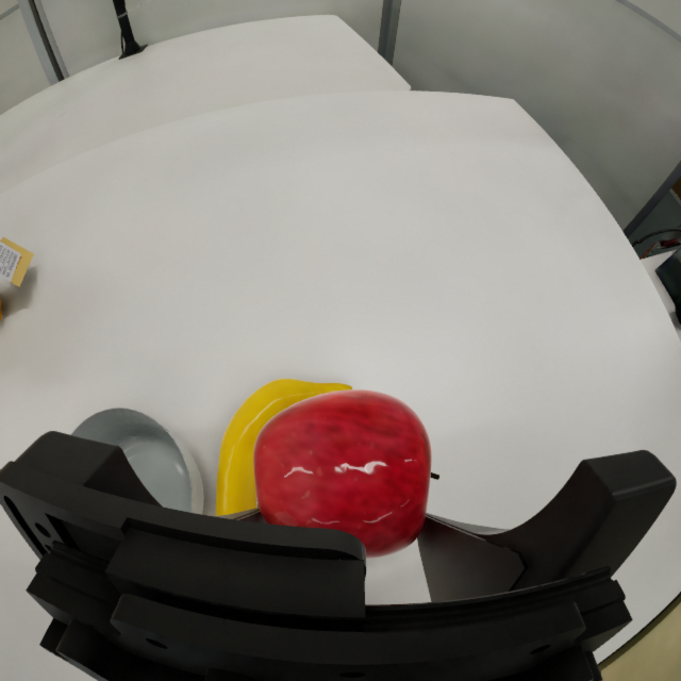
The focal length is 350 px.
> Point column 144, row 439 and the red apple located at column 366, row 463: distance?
217 mm
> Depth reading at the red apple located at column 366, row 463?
117 mm
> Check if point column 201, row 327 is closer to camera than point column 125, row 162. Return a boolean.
true
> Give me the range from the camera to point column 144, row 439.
248 mm
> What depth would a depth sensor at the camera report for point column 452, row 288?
317 mm
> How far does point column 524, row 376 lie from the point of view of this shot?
285 mm
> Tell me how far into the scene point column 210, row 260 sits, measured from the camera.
320 mm
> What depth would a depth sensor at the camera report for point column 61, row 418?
250 mm
